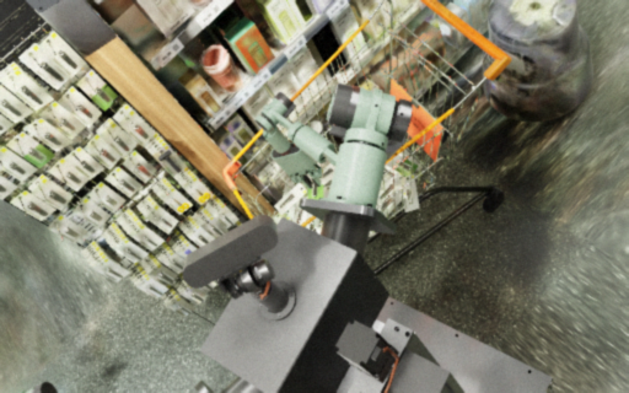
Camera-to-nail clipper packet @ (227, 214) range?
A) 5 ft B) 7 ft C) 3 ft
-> B) 7 ft
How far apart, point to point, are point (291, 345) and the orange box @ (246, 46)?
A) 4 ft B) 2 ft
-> A) 4 ft
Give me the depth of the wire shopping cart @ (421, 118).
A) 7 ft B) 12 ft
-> A) 7 ft
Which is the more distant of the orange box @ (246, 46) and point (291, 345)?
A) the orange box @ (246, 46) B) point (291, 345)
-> A) the orange box @ (246, 46)
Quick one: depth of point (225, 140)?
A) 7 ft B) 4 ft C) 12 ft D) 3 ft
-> A) 7 ft
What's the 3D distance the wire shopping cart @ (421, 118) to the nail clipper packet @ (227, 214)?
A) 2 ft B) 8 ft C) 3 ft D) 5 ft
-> A) 2 ft
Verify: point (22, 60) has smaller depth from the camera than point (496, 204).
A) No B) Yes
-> B) Yes
